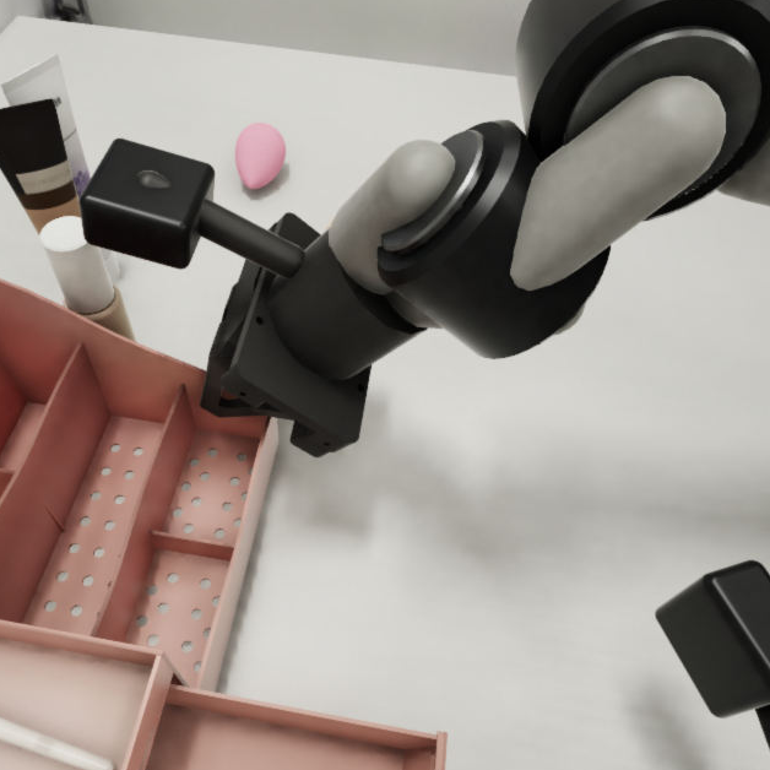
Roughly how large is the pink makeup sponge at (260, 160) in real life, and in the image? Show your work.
Real size ≈ 4.7 cm
Edge pixels: (260, 122), (260, 187)
Size in pixels = 187 - 122 = 65 px
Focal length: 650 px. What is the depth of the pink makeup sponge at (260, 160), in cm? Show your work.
Depth = focal length · real size / size in pixels = 650 · 4.7 / 65 = 47.0 cm
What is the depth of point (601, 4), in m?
0.16
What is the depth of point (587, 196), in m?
0.17
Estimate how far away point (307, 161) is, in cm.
53.4
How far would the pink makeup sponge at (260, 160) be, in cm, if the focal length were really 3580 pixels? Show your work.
Depth = focal length · real size / size in pixels = 3580 · 4.7 / 65 = 258.9 cm
